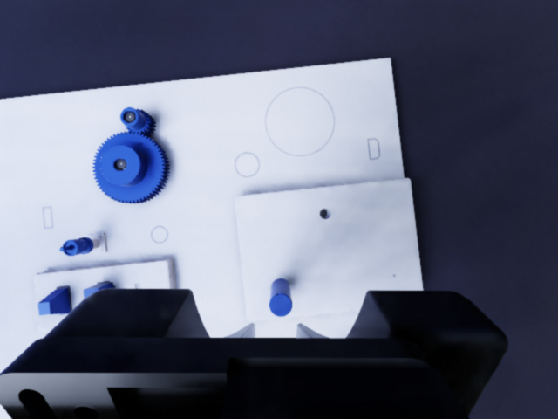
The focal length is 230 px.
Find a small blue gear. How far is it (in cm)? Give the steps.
Pixel: (142, 119)
Opposite edges: (136, 133), (140, 110)
Apparent size = sqrt((140 - 136)^2 + (133 - 110)^2) = 23 px
True size: about 2.1 cm
Distance from the camera = focal length * true size / apparent size = 230 * 2.1 / 23 = 21.0 cm
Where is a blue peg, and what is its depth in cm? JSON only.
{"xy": [280, 299], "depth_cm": 15.5}
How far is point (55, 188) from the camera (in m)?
0.21
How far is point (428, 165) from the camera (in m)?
0.21
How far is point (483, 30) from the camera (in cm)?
21.4
